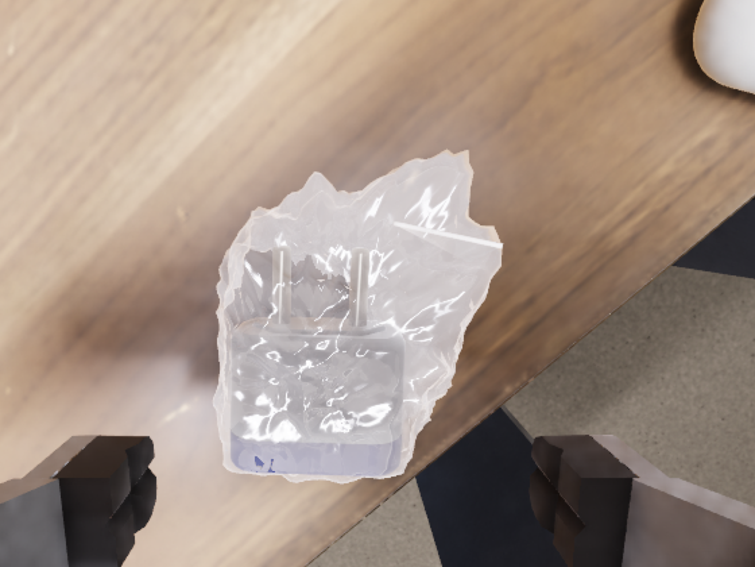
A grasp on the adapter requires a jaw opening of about 6.0 cm.
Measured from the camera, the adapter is 9.9 cm away.
